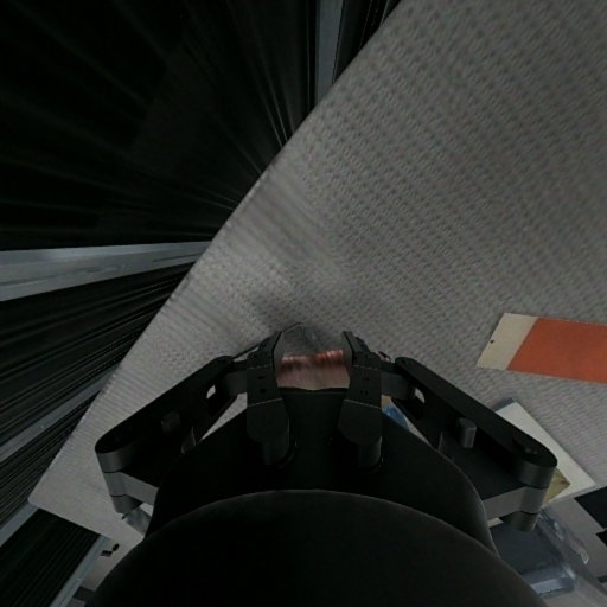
Distance, the point at (227, 545) to the orange strip near (574, 358) (cm)?
36.3
The point at (411, 408) and the orange strip near (574, 358): which of them is farther from the lens?
orange strip near (574, 358)
Estimate depth: the point at (227, 545). Measure in cm.
2.1
Tell me which of the point at (536, 427) and the point at (326, 358) is more distant from the lens.
point at (536, 427)
What's the distance to the point at (516, 588) from the camera position (cm)?
2.1
